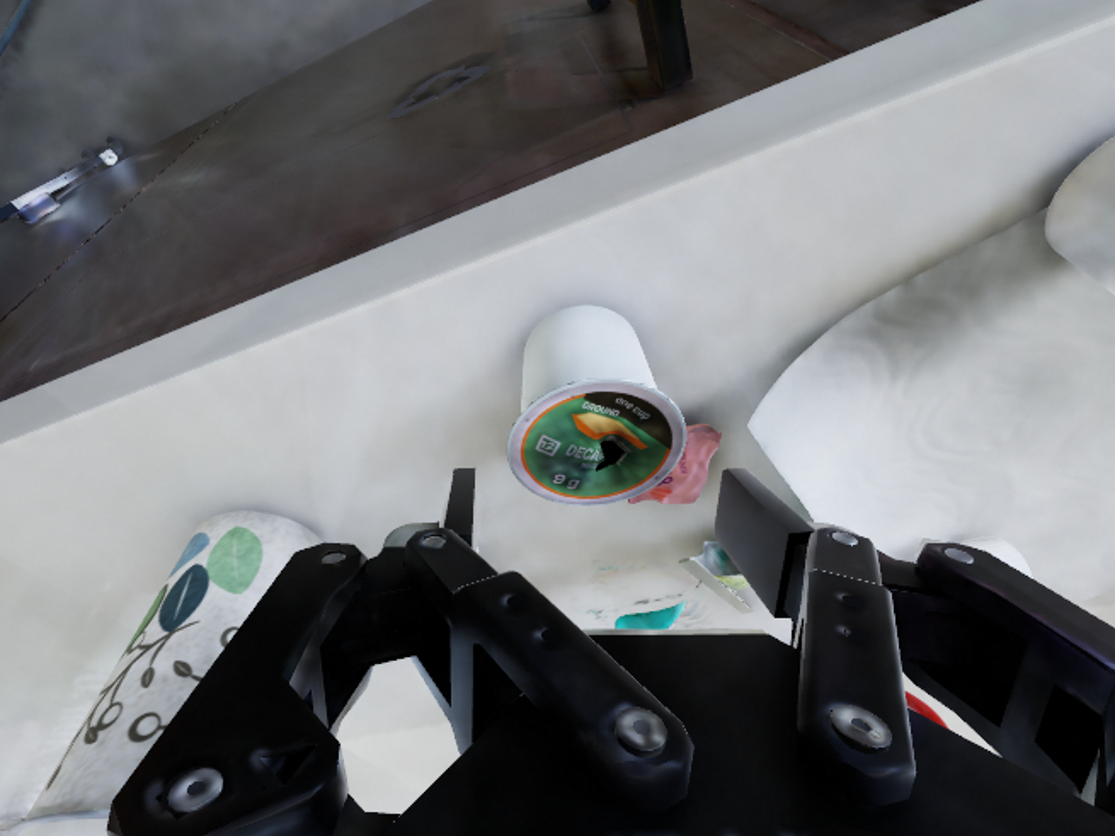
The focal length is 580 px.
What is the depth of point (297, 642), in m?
0.086
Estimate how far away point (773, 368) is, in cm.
20.3
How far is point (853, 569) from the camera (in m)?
0.105
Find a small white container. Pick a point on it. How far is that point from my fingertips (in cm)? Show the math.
Where the fingertips would meet: pixel (593, 492), depth ≈ 16.8 cm
Small white container: pixel (598, 429), depth ≈ 15.9 cm
Ahead = object depth − fingertip depth = 15.9 − 16.8 = -0.9 cm
Right of the fingertips ≈ 0.0 cm
Down from the fingertips ≈ -1.8 cm
Total distance = √(ahead² + right² + down²) = √((-0.9)² + 0.0² + (-1.8)²) = 2.0 cm
